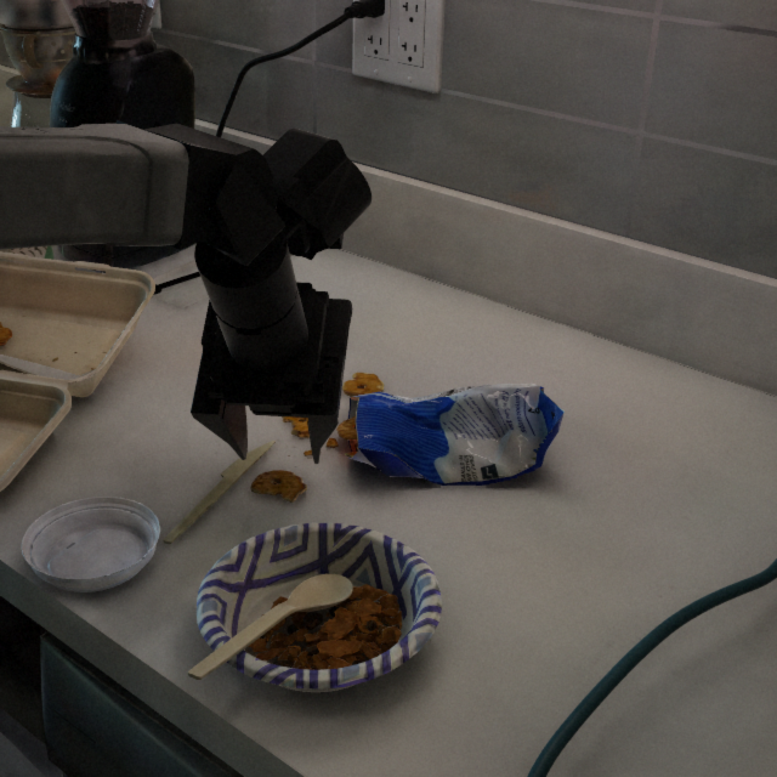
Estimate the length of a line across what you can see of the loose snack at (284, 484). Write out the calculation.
True size ≈ 4.1 cm
Edges: (256, 477), (305, 490)
Size in the image = √((305 - 256)² + (490 - 477)²) = 51 px
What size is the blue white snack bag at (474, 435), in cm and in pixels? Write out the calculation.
True size ≈ 17.2 cm
Edges: (349, 444), (559, 430)
Size in the image = √((559 - 349)² + (444 - 430)²) = 210 px
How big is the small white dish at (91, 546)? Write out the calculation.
True size ≈ 9.1 cm
Edges: (21, 544), (156, 544)
Size in the image = 156 - 21 = 135 px
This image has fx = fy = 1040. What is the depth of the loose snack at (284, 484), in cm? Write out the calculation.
Depth = focal length · true size / size in the image = 1040 · 4.1 / 51 = 83.6 cm
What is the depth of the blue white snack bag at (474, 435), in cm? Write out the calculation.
Depth = focal length · true size / size in the image = 1040 · 17.2 / 210 = 85.2 cm
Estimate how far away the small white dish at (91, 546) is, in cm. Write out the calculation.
Depth = focal length · true size / size in the image = 1040 · 9.1 / 135 = 70.1 cm
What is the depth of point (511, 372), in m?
0.982
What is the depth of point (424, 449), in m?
0.814
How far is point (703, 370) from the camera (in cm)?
99.2
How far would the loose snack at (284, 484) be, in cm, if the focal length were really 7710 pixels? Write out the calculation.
Depth = focal length · true size / size in the image = 7710 · 4.1 / 51 = 619.8 cm
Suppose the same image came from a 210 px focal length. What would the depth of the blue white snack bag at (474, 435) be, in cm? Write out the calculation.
Depth = focal length · true size / size in the image = 210 · 17.2 / 210 = 17.2 cm
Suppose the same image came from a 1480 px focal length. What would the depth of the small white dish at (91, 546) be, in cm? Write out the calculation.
Depth = focal length · true size / size in the image = 1480 · 9.1 / 135 = 99.8 cm
